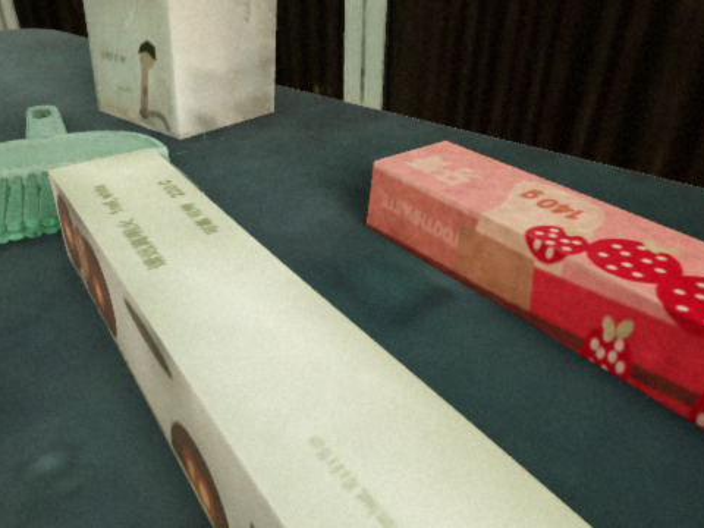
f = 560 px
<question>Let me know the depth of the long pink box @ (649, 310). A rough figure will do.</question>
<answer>Approx. 16cm.</answer>
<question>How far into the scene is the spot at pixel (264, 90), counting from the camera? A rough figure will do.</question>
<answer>Approx. 42cm.</answer>
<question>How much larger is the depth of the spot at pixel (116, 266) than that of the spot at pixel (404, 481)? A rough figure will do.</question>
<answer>Approx. 6cm.</answer>
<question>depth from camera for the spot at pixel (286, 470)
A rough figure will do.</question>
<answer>Approx. 10cm.</answer>
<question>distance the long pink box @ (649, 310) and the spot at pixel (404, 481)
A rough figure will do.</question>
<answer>Approx. 10cm.</answer>
